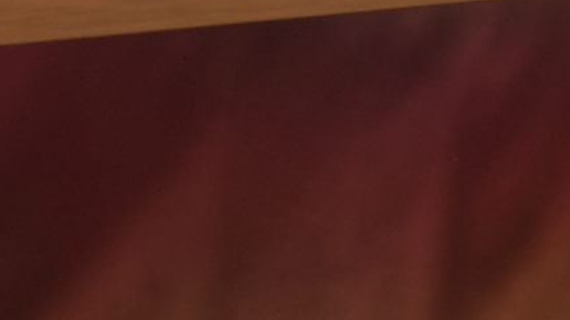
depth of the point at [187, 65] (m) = 0.788
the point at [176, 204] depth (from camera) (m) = 0.797
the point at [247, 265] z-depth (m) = 0.806
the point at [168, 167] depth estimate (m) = 0.794
